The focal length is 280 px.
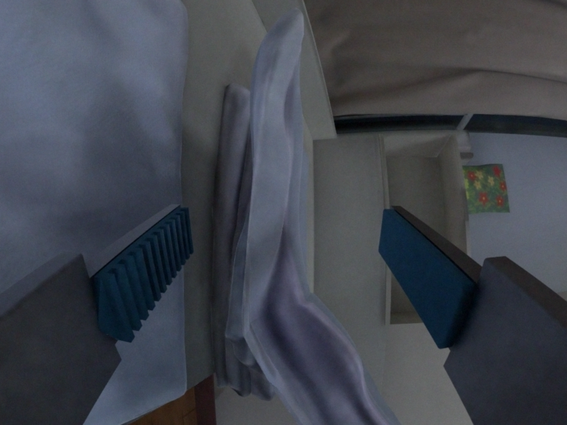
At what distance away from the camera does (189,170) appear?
0.833 ft

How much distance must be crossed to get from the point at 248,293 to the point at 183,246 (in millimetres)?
26

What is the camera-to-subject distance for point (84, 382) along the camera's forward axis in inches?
1.34

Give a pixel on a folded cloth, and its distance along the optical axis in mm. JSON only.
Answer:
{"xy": [287, 321], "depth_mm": 91}

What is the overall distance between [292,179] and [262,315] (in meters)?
0.055

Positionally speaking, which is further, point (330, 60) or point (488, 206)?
point (488, 206)

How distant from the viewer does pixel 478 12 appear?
413 millimetres

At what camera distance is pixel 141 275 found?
2.18 inches

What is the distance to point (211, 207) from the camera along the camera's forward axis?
29.4 cm

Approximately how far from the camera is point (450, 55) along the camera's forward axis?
578mm

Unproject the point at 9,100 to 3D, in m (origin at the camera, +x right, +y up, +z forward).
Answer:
(-0.131, 0.053, 0.076)

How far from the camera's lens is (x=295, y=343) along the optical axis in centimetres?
8.8

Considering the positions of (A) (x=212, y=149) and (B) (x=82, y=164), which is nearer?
(B) (x=82, y=164)

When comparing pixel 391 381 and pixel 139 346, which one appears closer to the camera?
pixel 139 346

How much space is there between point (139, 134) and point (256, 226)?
149 millimetres

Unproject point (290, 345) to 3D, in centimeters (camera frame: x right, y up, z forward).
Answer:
(0.2, -4.6, 8.8)

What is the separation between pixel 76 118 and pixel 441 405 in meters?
1.225

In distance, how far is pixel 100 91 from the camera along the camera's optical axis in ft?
0.445
